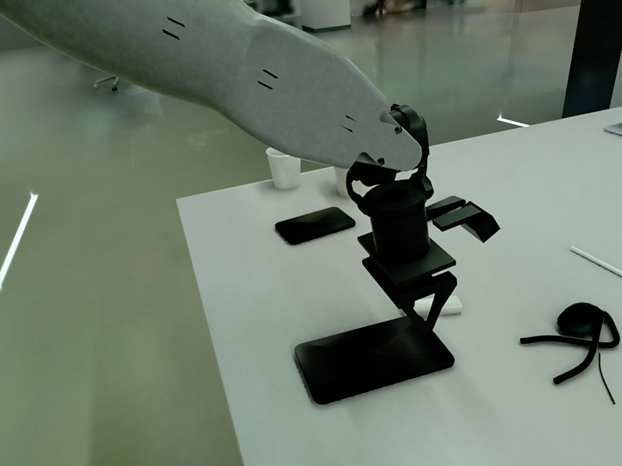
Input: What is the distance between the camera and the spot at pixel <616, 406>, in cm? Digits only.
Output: 51.8
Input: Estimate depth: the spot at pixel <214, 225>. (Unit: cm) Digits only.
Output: 93.6
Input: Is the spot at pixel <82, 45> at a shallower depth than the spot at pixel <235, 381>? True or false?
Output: True.
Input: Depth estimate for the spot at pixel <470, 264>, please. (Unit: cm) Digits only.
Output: 76.3
